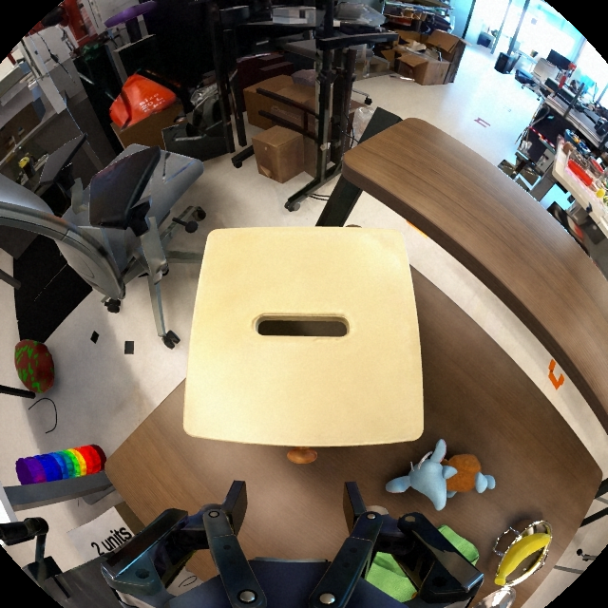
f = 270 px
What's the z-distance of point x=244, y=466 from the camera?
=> 22.7 centimeters
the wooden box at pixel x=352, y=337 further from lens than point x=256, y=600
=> yep
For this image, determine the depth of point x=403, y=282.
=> 17.3 centimeters
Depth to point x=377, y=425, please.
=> 14.2 centimeters
